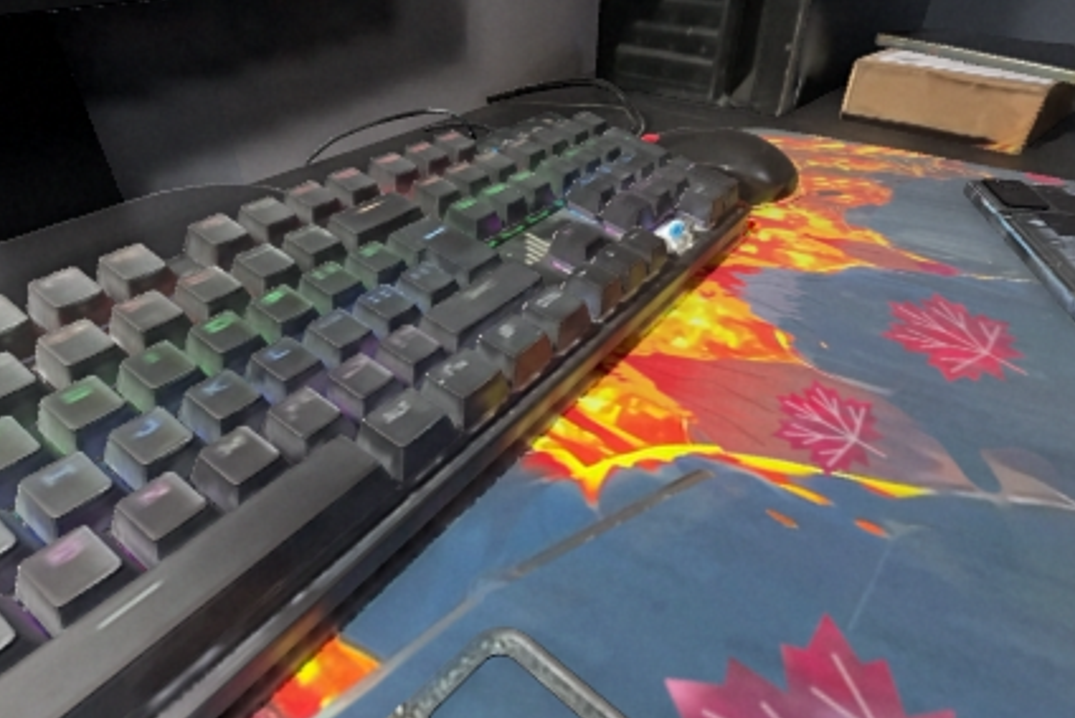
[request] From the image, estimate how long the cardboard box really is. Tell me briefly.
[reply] At its longest, the cardboard box measures roughly 15.1 cm.
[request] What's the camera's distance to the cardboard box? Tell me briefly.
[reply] The depth at the cardboard box is 42.8 cm.
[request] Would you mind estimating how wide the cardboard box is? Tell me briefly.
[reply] Measured across, the cardboard box comes to 5.4 cm.
